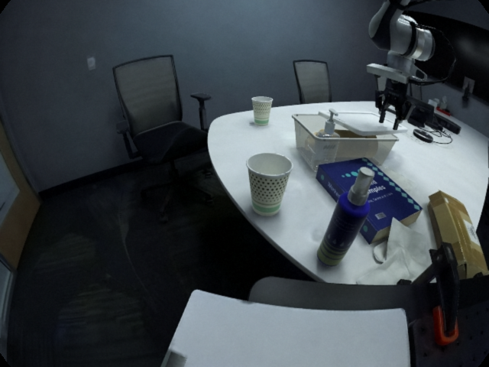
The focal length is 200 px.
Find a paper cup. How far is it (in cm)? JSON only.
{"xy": [267, 176], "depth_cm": 35.4}
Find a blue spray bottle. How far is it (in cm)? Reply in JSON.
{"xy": [336, 230], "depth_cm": 27.6}
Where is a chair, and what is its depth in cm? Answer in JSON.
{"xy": [316, 82], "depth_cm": 162.0}
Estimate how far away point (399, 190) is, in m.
0.42
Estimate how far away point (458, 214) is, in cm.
31.4
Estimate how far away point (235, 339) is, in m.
0.12
